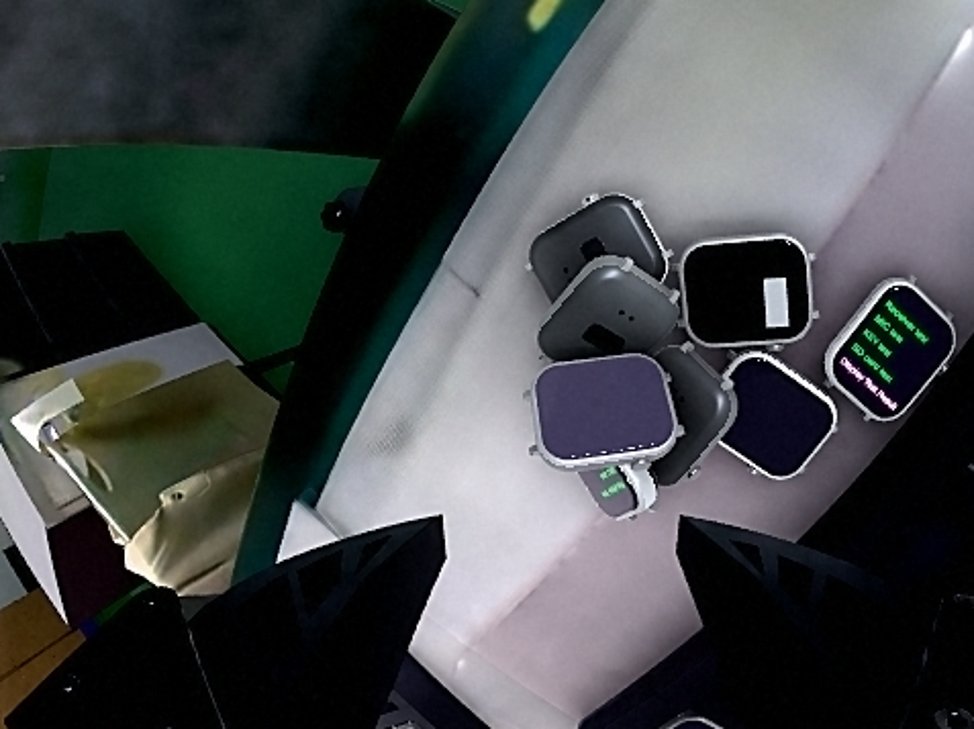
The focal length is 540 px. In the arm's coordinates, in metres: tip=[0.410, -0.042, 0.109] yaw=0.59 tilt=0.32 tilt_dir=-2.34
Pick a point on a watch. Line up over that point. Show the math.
Watch: at (576, 431)
Going straight down, the gripper lands at: (609, 466)
Gap right in the picture: about -0.011 m
Gap up in the picture: about 0.011 m
Picture right, in the arm's axes = (cos(yaw), sin(yaw)) = (cos(0.59), sin(0.59)) = (0.831, 0.556)
Picture up, in the arm's axes = (-sin(yaw), cos(yaw)) = (-0.556, 0.831)
Move = gap right * picture right + gap up * picture up = -0.011 * (0.831, 0.556) + 0.011 * (-0.556, 0.831) = (-0.015, 0.003) m
Target = tip + move = (0.410, -0.042) + (-0.015, 0.003) = (0.395, -0.039) m
Distance to move = sqrt((-0.015)^2 + 0.003^2) = 0.015 m
Lined up before moving (within 0.02 m)? 0.015 < 0.02, so yes
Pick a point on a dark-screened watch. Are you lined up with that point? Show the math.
Dark-screened watch: at (762, 423)
Going straight down, the gripper lands at: (609, 466)
Gap right in the picture: about 0.048 m
Gap up in the picture: about 0.007 m
Picture right, in the arm's axes = (cos(yaw), sin(yaw)) = (cos(0.59), sin(0.59)) = (0.831, 0.556)
Picture up, in the arm's axes = (-sin(yaw), cos(yaw)) = (-0.556, 0.831)
Move = gap right * picture right + gap up * picture up = 0.048 * (0.831, 0.556) + 0.007 * (-0.556, 0.831) = (0.036, 0.033) m
Target = tip + move = (0.410, -0.042) + (0.036, 0.033) = (0.446, -0.009) m
Distance to move = sqrt(0.036^2 + 0.033^2) = 0.049 m
Lined up (within 0.02 m)? 0.049 >= 0.02, so no
